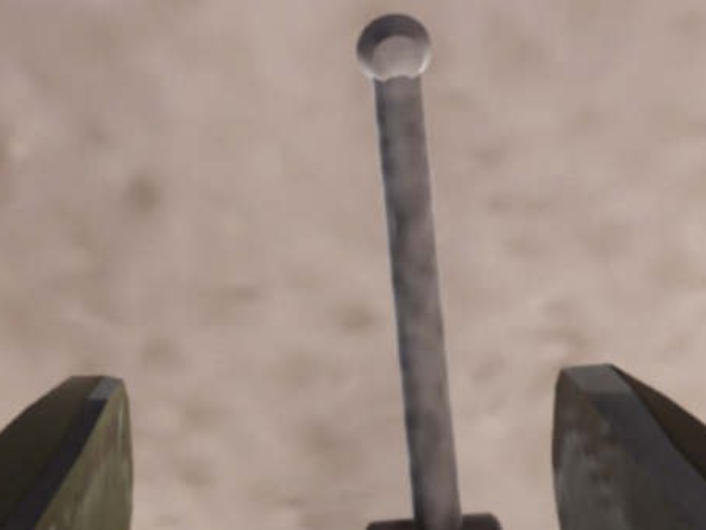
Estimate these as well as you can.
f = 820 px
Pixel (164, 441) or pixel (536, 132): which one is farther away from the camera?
Pixel (164, 441).
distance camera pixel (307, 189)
19.8 centimeters.
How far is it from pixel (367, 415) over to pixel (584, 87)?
11.0 centimeters.
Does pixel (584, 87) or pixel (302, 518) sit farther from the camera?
Pixel (302, 518).
